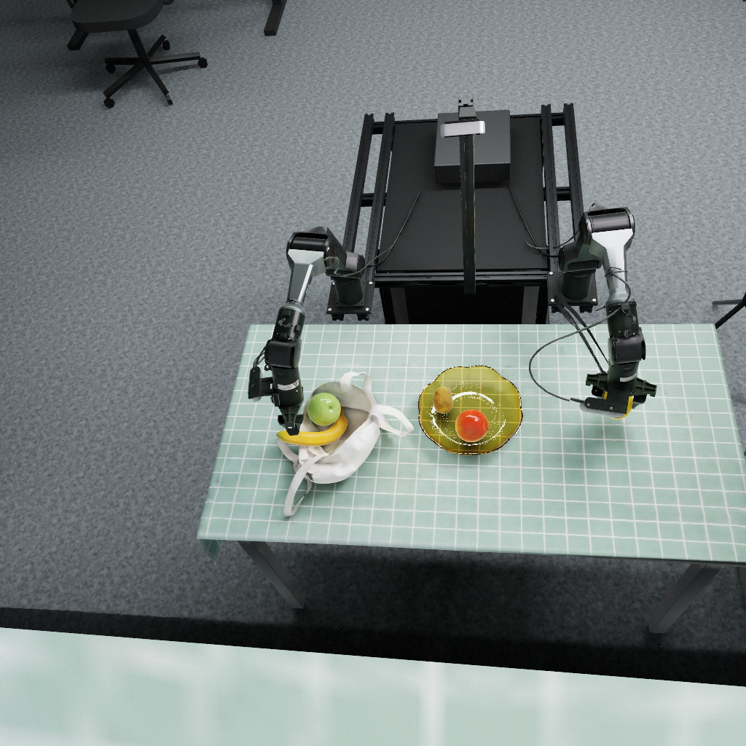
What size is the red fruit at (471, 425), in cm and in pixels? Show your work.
Physical size ~ 7.6 cm
Edge pixels: (456, 433), (486, 418)
Size in pixels = sqrt((486 - 456)**2 + (433 - 418)**2) = 34 px
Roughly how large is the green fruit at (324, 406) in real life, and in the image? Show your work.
Physical size ~ 7.7 cm
Edge pixels: (324, 392), (324, 425)
Size in pixels = 425 - 392 = 33 px
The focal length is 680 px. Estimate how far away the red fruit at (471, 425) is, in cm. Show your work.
Distance = focal length * physical size / size in pixels = 680 * 7.6 / 34 = 152.0 cm
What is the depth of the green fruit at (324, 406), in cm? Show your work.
Distance = focal length * physical size / size in pixels = 680 * 7.7 / 33 = 158.7 cm
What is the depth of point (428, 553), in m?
2.242
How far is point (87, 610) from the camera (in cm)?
228.5
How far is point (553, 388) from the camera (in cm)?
166.2
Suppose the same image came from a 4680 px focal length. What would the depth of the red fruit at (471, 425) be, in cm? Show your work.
Distance = focal length * physical size / size in pixels = 4680 * 7.6 / 34 = 1046.1 cm
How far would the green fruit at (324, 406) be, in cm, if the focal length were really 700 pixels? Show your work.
Distance = focal length * physical size / size in pixels = 700 * 7.7 / 33 = 163.3 cm
